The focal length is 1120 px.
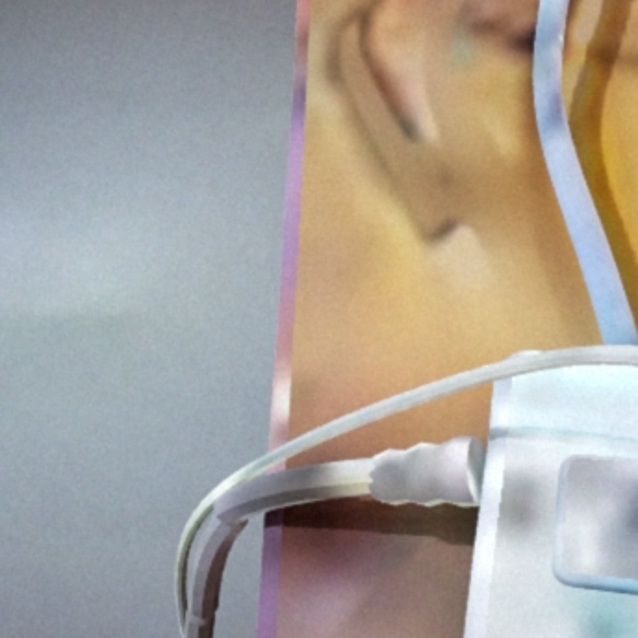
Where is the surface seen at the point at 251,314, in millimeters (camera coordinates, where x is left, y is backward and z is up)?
(69, -1151, 5)

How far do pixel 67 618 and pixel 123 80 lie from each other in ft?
2.295

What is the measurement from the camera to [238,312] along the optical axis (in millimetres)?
1154

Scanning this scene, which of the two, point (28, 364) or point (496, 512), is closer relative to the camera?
point (496, 512)

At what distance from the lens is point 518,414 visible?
7.00 inches

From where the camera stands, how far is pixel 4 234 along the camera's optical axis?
1.245 meters

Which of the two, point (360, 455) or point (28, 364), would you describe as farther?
point (28, 364)

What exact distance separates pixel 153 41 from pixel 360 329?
128.1 centimetres

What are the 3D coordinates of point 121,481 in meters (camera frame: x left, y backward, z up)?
(0.183, -1.041, -0.151)

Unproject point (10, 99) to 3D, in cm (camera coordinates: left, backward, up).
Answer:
(37.7, -138.5, 26.8)

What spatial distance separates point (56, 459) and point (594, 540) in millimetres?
951

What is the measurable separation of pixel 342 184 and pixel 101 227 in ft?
3.364

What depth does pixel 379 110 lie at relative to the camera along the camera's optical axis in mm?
263

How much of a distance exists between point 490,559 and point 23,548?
908 millimetres

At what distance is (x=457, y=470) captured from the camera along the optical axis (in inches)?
6.79

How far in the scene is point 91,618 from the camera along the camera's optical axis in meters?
0.959

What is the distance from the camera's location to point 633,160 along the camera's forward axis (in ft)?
0.811

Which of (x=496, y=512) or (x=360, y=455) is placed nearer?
(x=496, y=512)

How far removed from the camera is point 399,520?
0.646 ft

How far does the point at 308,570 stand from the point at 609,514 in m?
0.055

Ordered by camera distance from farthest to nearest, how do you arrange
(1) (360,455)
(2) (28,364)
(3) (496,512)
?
1. (2) (28,364)
2. (1) (360,455)
3. (3) (496,512)

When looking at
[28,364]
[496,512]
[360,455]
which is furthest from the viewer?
[28,364]

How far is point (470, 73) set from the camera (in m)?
0.269
